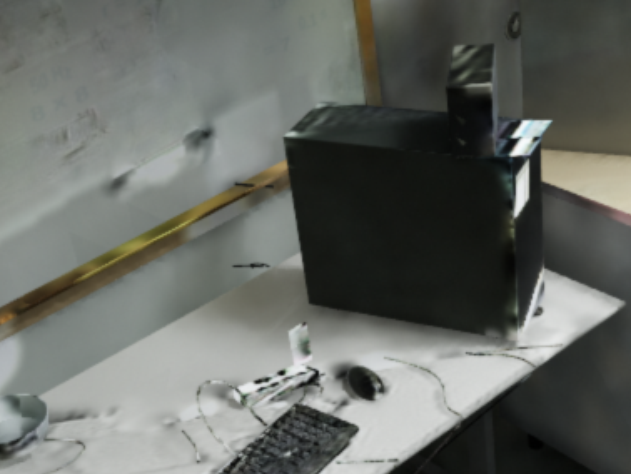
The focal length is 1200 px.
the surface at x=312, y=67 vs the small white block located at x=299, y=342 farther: the surface at x=312, y=67
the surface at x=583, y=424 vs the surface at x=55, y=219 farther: the surface at x=583, y=424
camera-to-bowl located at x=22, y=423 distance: 243 cm
